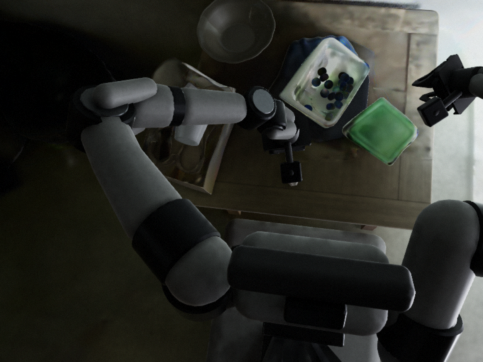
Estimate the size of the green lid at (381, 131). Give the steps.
Actual size ≈ 13.1 cm
Opposite edges: (360, 112), (403, 150)
Apparent size = √((403 - 360)² + (150 - 112)²) = 57 px
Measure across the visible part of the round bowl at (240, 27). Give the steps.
Actual size ≈ 20.3 cm
Opposite edges: (196, 31), (274, 31)
Apparent size = 274 - 196 = 78 px
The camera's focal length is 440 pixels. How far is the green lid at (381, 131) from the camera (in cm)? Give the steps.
Distance = focal length · actual size / apparent size = 440 · 13.1 / 57 = 101.1 cm
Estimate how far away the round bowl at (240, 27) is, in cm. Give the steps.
Distance = focal length · actual size / apparent size = 440 · 20.3 / 78 = 114.5 cm
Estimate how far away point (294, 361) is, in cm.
56.8
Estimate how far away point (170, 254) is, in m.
0.475
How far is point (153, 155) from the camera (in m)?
1.100
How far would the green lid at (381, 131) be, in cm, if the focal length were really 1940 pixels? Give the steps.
Distance = focal length · actual size / apparent size = 1940 · 13.1 / 57 = 445.9 cm
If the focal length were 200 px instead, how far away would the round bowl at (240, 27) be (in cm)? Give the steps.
Distance = focal length · actual size / apparent size = 200 · 20.3 / 78 = 52.1 cm
